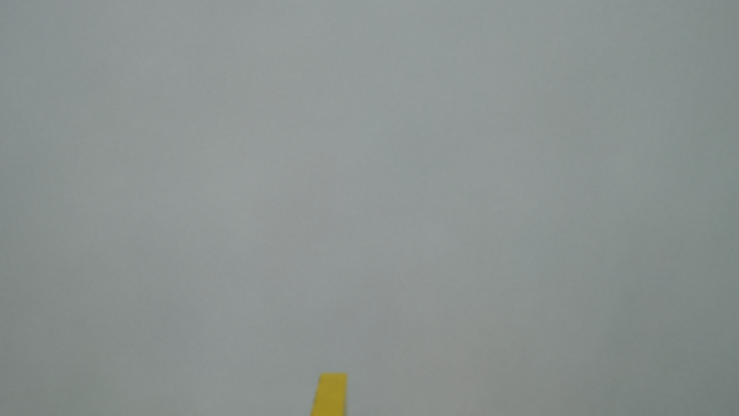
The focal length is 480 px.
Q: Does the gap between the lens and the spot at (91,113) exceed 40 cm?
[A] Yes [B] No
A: [A] Yes
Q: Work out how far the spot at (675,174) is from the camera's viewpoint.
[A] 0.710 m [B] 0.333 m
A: [A] 0.710 m
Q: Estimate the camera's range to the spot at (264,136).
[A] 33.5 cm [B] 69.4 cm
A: [B] 69.4 cm
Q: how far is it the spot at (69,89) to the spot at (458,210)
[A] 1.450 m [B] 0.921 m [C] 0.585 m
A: [C] 0.585 m
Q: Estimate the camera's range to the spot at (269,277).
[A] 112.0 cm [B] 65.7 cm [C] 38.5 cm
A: [B] 65.7 cm
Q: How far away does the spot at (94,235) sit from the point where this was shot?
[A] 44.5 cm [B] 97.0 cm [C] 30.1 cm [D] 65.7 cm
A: [D] 65.7 cm
